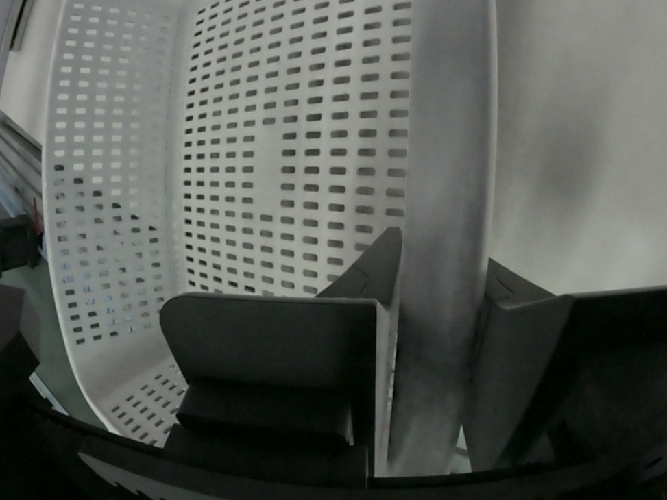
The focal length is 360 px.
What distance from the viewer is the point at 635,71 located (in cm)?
14.2

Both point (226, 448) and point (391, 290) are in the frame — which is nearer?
point (226, 448)

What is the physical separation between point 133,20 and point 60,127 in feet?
0.83

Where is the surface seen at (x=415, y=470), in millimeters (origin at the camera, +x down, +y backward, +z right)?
(51, -69, 17)

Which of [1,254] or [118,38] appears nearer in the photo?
[118,38]

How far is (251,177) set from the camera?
8.23 inches

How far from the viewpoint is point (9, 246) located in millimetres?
359

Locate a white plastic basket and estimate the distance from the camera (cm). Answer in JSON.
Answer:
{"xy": [437, 142], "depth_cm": 5.4}

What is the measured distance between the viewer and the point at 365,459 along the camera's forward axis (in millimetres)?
41

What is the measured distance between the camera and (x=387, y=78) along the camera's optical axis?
0.15m

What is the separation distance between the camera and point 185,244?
257mm

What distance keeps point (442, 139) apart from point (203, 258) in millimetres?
225

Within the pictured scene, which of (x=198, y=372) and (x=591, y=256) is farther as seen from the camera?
(x=591, y=256)

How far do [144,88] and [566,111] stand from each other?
0.929 feet

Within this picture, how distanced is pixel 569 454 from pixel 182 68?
0.970ft

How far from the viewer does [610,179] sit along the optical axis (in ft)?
0.54

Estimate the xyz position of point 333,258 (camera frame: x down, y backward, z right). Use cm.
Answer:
(0.6, -24.0, 0.0)

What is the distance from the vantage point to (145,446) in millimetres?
47
